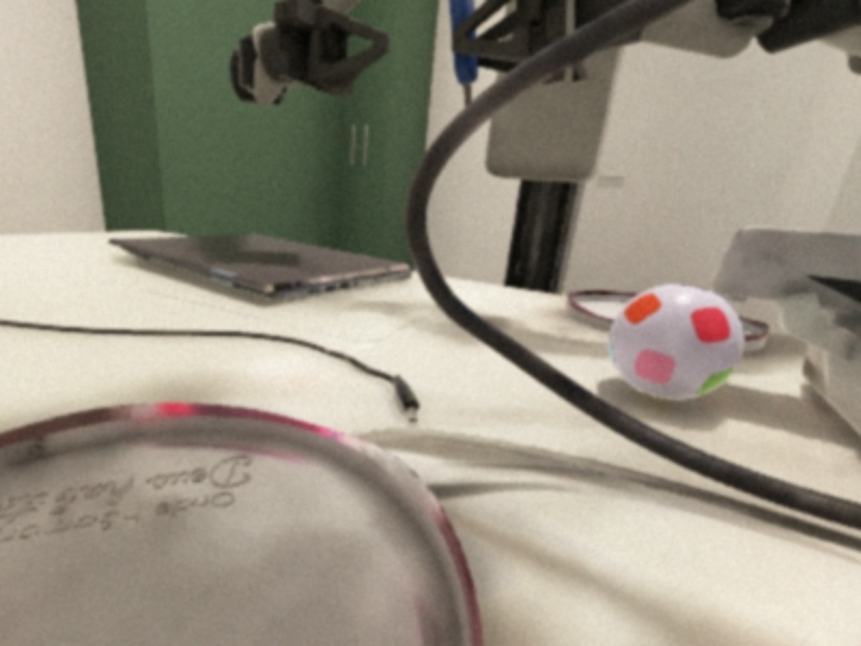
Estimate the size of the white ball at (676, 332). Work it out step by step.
Actual size ≈ 6.5 cm
Endpoints: (676, 284), (676, 399)
Size in the image = 399 - 284 = 115 px
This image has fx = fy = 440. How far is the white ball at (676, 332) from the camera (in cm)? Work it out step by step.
Depth = focal length · actual size / size in the image = 440 · 6.5 / 115 = 24.9 cm
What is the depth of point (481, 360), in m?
0.30
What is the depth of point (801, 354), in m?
0.38
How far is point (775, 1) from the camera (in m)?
0.28
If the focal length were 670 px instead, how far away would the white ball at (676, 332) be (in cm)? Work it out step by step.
Depth = focal length · actual size / size in the image = 670 · 6.5 / 115 = 37.9 cm
